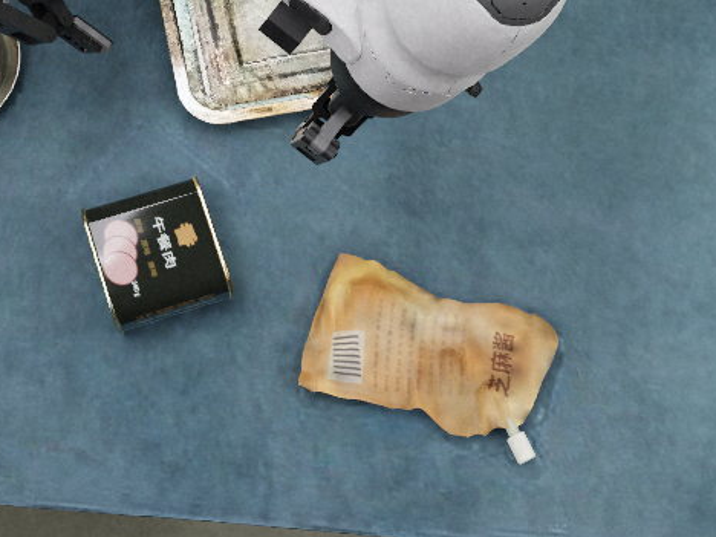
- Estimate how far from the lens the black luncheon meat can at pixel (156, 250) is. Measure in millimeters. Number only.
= 1024
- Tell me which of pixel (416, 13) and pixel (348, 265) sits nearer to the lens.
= pixel (416, 13)
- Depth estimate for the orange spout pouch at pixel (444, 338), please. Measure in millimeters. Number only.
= 1057
